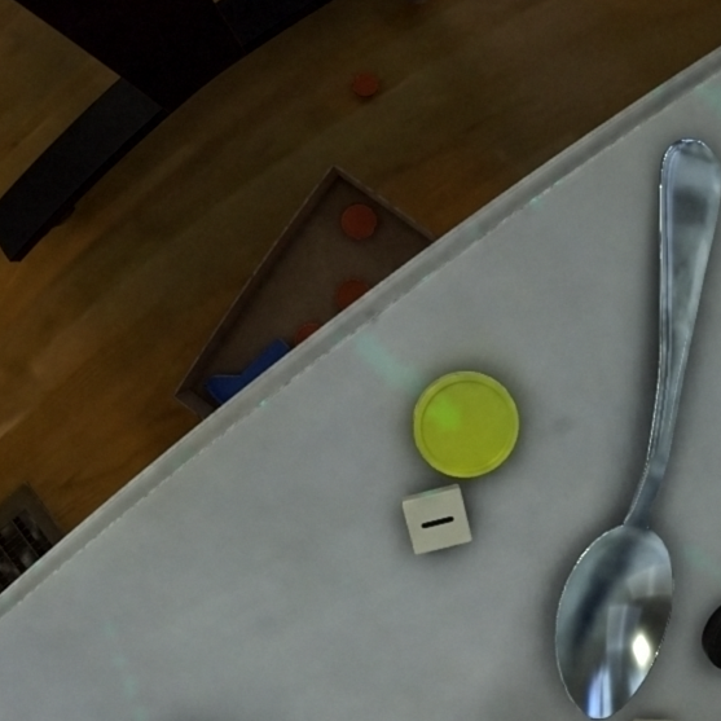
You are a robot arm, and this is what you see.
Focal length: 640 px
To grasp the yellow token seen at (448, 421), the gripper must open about 0.033 metres.
